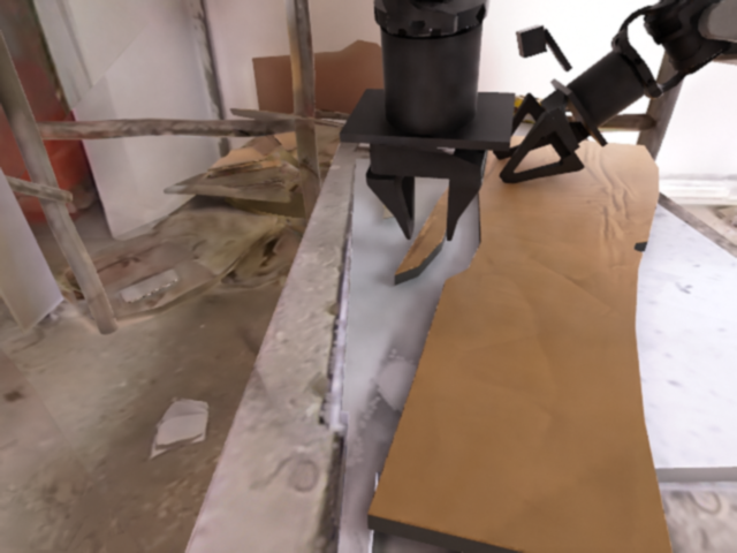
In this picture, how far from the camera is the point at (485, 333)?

0.28 m

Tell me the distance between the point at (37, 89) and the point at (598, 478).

1.65 m

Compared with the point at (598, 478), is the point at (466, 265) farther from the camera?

yes

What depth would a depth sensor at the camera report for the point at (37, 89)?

1.34 m

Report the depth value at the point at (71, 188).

1.49 m

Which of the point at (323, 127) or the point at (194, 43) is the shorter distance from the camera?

the point at (323, 127)

